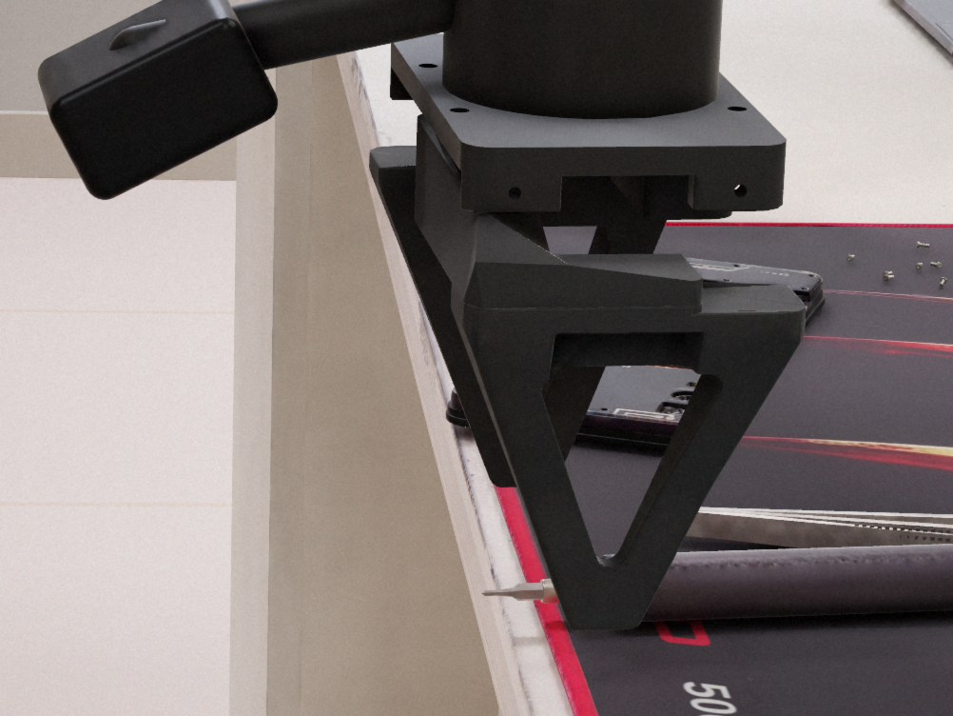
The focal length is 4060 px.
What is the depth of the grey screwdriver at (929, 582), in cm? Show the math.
Actual size ≈ 1.6 cm
Edges: (928, 544), (930, 611)
Size in the image = √((930 - 928)² + (611 - 544)²) = 67 px
Depth = focal length × actual size / size in the image = 4060 × 1.6 / 67 = 97.0 cm
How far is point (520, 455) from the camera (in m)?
0.80
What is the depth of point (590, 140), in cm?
79.2
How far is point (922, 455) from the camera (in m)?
1.09
